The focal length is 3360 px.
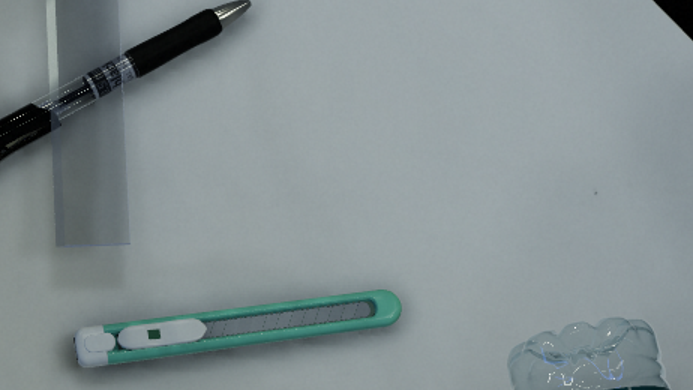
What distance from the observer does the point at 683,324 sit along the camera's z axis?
1302 mm

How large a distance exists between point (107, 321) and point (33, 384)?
1.47 inches

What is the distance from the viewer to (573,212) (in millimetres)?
1313

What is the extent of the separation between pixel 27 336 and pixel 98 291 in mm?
32

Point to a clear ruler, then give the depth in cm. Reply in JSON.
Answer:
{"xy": [96, 206], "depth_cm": 127.7}

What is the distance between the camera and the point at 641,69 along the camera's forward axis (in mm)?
1333

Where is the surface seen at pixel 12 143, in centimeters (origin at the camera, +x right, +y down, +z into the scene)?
(-12.9, -2.0, 129.4)

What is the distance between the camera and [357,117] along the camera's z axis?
1.317m

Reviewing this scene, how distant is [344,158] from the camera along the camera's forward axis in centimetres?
131.2

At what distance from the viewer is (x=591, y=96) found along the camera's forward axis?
1328 mm

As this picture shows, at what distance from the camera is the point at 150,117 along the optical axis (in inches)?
51.60

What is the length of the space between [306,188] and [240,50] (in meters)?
0.062

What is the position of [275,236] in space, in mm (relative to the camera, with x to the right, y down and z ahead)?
(-28, 16, 1300)

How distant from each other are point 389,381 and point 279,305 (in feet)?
0.168

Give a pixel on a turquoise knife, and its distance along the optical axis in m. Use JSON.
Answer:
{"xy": [330, 311], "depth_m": 1.287}

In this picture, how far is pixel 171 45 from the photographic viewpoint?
51.51 inches
